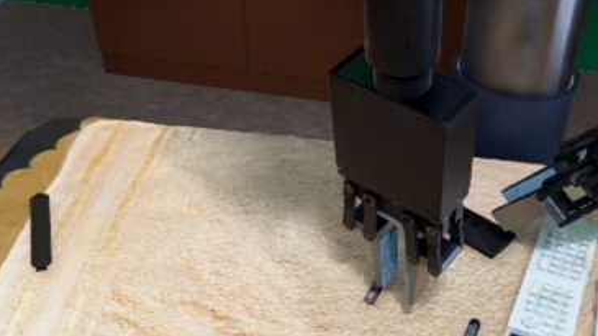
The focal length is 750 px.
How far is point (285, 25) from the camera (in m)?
2.276
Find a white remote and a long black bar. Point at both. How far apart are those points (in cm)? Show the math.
White remote: pixel (567, 254), depth ≈ 71.8 cm
Long black bar: pixel (38, 202), depth ≈ 75.0 cm
Difference across the image ≈ 52.5 cm
Depth difference = 75.0 - 71.8 = 3.2 cm
Total distance = sqrt(difference across the image^2 + depth difference^2) = sqrt(52.5^2 + 3.2^2) = 52.6 cm
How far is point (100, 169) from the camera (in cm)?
80.2
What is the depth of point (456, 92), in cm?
47.5
